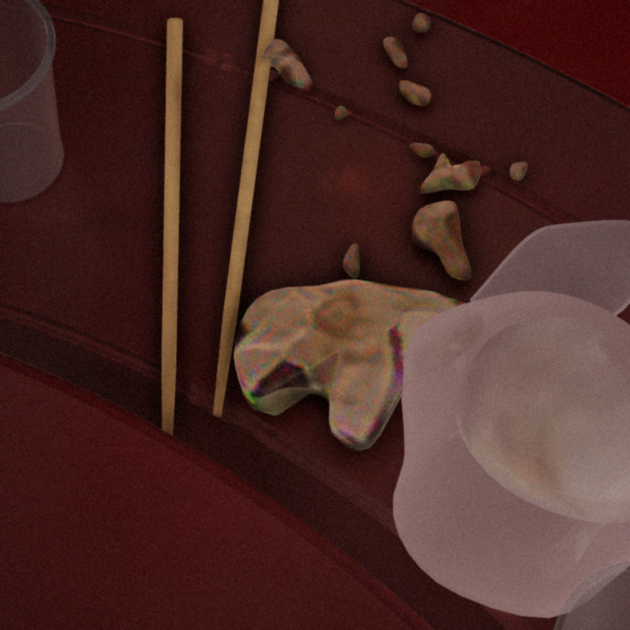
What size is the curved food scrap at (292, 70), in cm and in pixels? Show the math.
Physical size ≈ 2.6 cm
Endpoints: (269, 45), (307, 86)
Size in pixels = sqrt((307 - 269)^2 + (86 - 45)^2) = 56 px
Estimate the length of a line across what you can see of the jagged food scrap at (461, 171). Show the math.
Physical size ≈ 2.2 cm
Endpoints: (430, 173), (480, 170)
Size in pixels = sqrt((480 - 430)^2 + (173 - 170)^2) = 50 px
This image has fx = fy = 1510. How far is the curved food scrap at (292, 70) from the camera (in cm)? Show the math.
Distance = focal length * physical size / size in pixels = 1510 * 2.6 / 56 = 70.1 cm
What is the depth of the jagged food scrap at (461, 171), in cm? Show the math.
Distance = focal length * physical size / size in pixels = 1510 * 2.2 / 50 = 66.4 cm
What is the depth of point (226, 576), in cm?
54.8
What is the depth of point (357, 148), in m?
0.675
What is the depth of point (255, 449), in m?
0.609
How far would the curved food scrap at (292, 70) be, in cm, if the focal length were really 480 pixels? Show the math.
Distance = focal length * physical size / size in pixels = 480 * 2.6 / 56 = 22.3 cm
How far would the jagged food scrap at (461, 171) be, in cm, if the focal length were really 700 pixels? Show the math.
Distance = focal length * physical size / size in pixels = 700 * 2.2 / 50 = 30.8 cm
